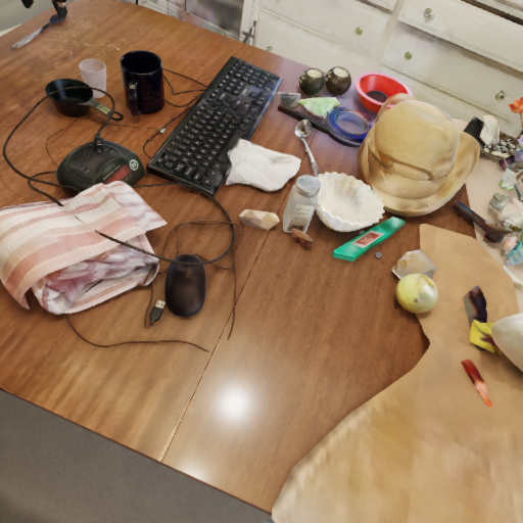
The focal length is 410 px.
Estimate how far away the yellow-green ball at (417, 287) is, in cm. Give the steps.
Actual span ≈ 6.4 cm
Opposite edges: (417, 273), (417, 313)
Span in pixels = 313 - 273 = 40 px
Depth = focal length × actual span / span in pixels = 410 × 6.4 / 40 = 65.6 cm
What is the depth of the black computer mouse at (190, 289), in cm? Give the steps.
Actual span ≈ 6.2 cm
Opposite edges: (164, 289), (206, 289)
Span in pixels = 206 - 164 = 42 px
Depth = focal length × actual span / span in pixels = 410 × 6.2 / 42 = 60.5 cm
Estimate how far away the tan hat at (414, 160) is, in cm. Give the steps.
Actual span ≈ 22.2 cm
Opposite edges: (366, 134), (461, 186)
Span in pixels = √((461 - 366)² + (186 - 134)²) = 108 px
Depth = focal length × actual span / span in pixels = 410 × 22.2 / 108 = 84.3 cm
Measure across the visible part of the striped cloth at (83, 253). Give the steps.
Actual span ≈ 16.5 cm
Opposite edges: (70, 198), (96, 304)
Span in pixels = √((96 - 70)² + (304 - 198)²) = 109 px
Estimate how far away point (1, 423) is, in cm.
120.6
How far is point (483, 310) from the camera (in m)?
0.71
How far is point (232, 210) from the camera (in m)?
0.76
